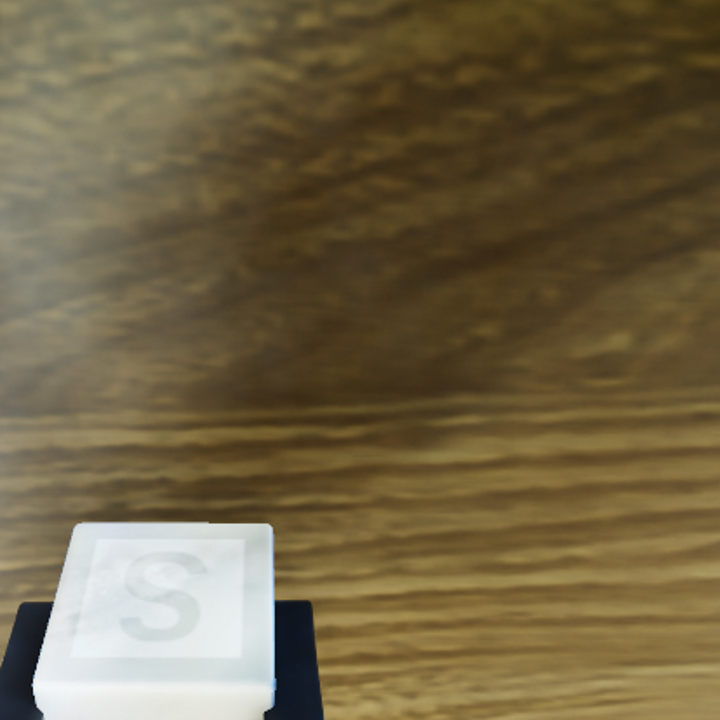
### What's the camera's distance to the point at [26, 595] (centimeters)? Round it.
16 cm

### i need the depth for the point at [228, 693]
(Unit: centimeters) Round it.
10 cm

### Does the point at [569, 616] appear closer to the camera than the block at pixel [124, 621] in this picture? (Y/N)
N

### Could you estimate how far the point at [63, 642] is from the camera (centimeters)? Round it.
10 cm

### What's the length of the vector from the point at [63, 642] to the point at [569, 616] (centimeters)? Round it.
10 cm

